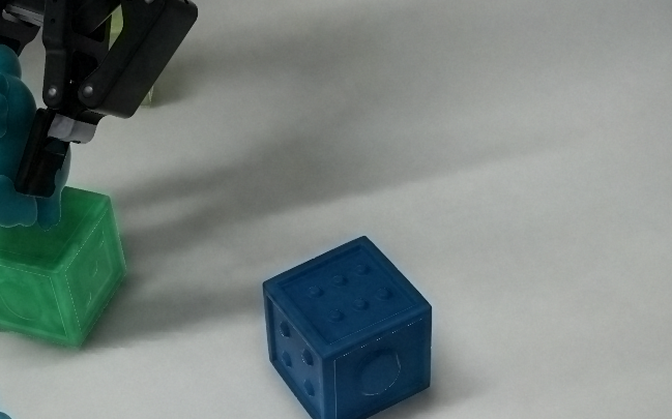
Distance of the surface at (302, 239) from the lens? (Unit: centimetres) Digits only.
67.7
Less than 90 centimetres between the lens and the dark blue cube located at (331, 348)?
Yes.
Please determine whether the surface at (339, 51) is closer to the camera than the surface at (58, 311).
No.
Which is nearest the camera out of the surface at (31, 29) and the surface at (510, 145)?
surface at (31, 29)
